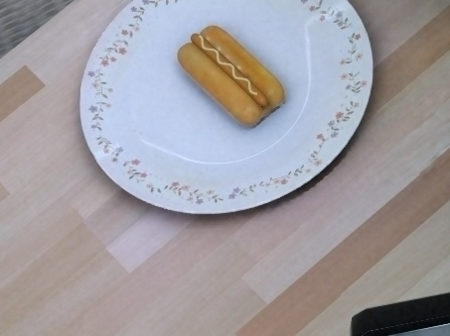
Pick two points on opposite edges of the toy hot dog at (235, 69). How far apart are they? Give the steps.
Physical size ≈ 5.0 cm
Endpoints: (210, 96), (251, 53)
Size in pixels = √((251 − 210)² + (96 − 53)²) = 59 px
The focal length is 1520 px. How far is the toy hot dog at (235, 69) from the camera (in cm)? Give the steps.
Distance = focal length × physical size ÷ size in pixels = 1520 × 5.0 ÷ 59 = 128.8 cm
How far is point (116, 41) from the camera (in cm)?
134.0
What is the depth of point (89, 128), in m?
1.293
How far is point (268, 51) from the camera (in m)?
1.311
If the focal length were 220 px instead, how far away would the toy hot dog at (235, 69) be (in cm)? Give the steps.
Distance = focal length × physical size ÷ size in pixels = 220 × 5.0 ÷ 59 = 18.6 cm
